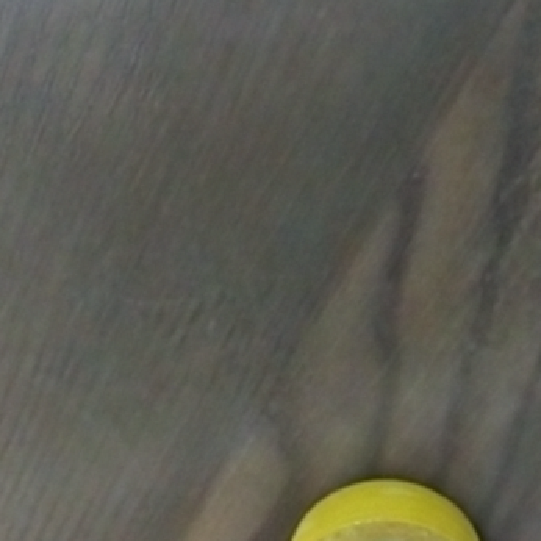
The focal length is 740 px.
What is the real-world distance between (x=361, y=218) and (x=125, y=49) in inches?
2.72

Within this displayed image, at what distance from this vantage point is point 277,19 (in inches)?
6.88

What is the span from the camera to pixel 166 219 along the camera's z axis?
0.192 m

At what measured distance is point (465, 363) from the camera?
0.618 feet

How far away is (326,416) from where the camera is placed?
198mm

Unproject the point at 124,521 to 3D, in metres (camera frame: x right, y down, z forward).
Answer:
(-0.039, 0.070, 0.216)

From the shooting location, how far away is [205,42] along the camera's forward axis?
17.9 centimetres

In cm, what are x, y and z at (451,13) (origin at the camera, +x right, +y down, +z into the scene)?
(4.2, -6.1, 16.8)

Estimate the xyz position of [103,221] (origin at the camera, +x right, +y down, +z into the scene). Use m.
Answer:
(-0.041, -0.013, 0.194)

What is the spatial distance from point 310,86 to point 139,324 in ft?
0.248

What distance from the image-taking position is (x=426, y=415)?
194mm

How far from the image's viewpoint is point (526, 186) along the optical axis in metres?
0.175

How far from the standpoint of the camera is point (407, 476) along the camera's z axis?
0.199 m

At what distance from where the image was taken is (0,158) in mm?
194
